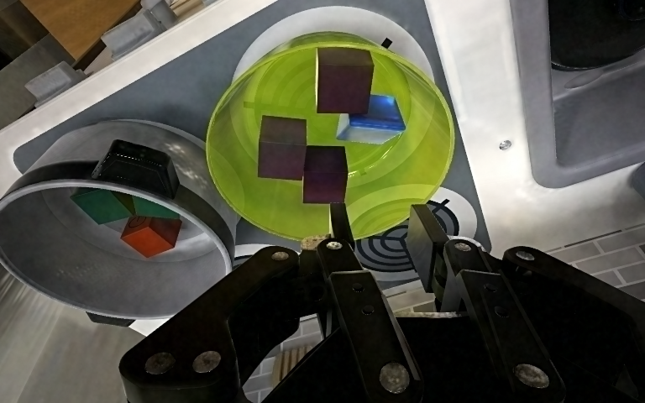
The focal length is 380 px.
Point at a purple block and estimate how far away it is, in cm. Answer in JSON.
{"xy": [285, 154], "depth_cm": 20.2}
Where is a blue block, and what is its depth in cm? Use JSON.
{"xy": [370, 129], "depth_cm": 19.0}
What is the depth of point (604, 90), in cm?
27.9
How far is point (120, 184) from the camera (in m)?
0.174
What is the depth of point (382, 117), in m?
0.189
